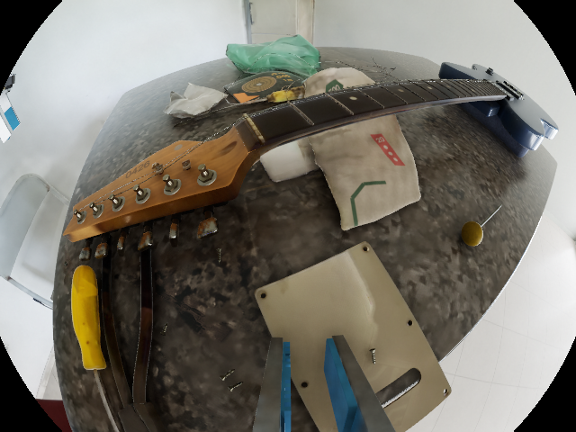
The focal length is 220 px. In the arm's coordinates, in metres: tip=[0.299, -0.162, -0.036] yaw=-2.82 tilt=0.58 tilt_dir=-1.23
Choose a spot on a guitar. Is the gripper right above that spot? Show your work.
Guitar: at (215, 171)
Spot straight below the gripper: (304, 353)
Offset right in the image ≈ -0.057 m
Offset up in the image ≈ 0.105 m
Image right, in the arm's axes = (cos(yaw), sin(yaw)) = (cos(-2.82), sin(-2.82)) = (-0.949, -0.316)
Image up, in the arm's axes = (-sin(yaw), cos(yaw)) = (0.316, -0.949)
Move = offset right × image right + offset up × image up = -0.057 × (-0.949, -0.316) + 0.105 × (0.316, -0.949) = (0.087, -0.082) m
Target = tip + move = (0.299, -0.162) + (0.087, -0.082) = (0.386, -0.244) m
Length of the move = √(0.087² + (-0.082)²) = 0.120 m
Lined up (within 0.02 m)? 0.120 ≥ 0.02, so no
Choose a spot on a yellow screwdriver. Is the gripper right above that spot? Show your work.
Yellow screwdriver: at (281, 95)
Spot straight below the gripper: (304, 353)
Offset right in the image ≈ -0.020 m
Offset up in the image ≈ 0.298 m
Image right, in the arm's axes = (cos(yaw), sin(yaw)) = (cos(-2.82), sin(-2.82)) = (-0.949, -0.316)
Image up, in the arm's axes = (-sin(yaw), cos(yaw)) = (0.316, -0.949)
Move = offset right × image right + offset up × image up = -0.020 × (-0.949, -0.316) + 0.298 × (0.316, -0.949) = (0.113, -0.276) m
Target = tip + move = (0.299, -0.162) + (0.113, -0.276) = (0.412, -0.438) m
Length of the move = √(0.113² + (-0.276)²) = 0.298 m
Lined up (within 0.02 m)? 0.298 ≥ 0.02, so no
